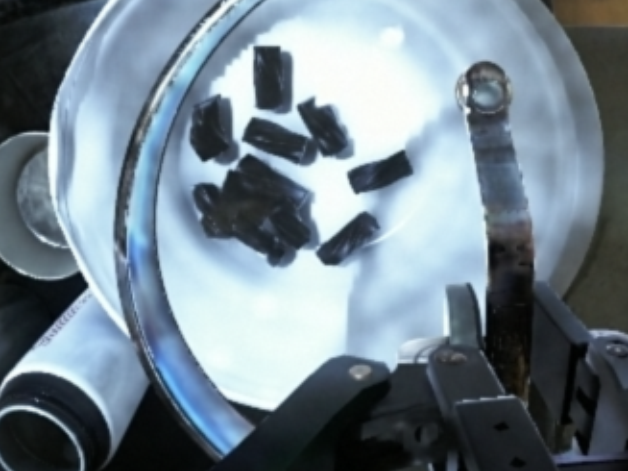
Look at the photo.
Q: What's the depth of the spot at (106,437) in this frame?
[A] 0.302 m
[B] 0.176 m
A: [A]
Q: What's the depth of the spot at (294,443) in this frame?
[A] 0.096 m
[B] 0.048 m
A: [A]
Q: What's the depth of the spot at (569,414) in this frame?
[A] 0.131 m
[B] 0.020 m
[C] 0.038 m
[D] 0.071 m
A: [A]
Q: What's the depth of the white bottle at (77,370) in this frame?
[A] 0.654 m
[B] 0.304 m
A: [B]
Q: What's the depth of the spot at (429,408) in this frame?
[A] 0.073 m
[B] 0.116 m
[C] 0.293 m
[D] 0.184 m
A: [B]
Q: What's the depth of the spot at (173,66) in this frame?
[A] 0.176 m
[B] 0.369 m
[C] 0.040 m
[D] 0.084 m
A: [A]
